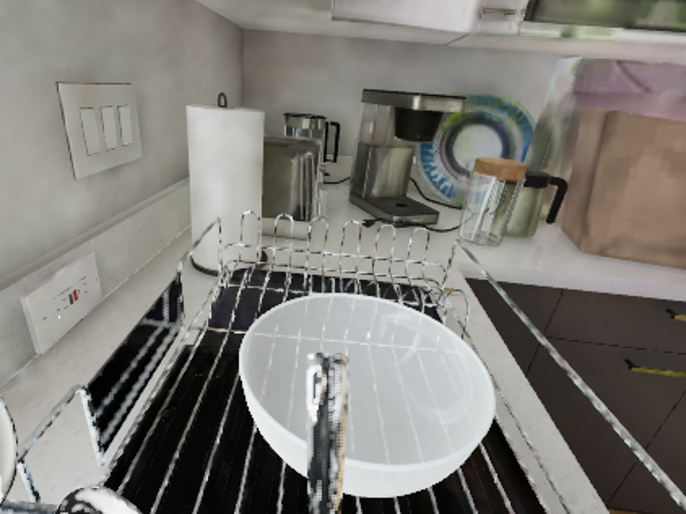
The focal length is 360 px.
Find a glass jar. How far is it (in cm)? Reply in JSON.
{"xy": [494, 197], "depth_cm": 84.6}
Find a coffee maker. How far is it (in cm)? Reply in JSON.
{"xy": [369, 189], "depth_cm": 109.6}
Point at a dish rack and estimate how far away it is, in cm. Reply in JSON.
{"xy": [228, 482], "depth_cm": 26.5}
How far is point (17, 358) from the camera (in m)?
0.423
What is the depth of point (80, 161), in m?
0.514
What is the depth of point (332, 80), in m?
1.258
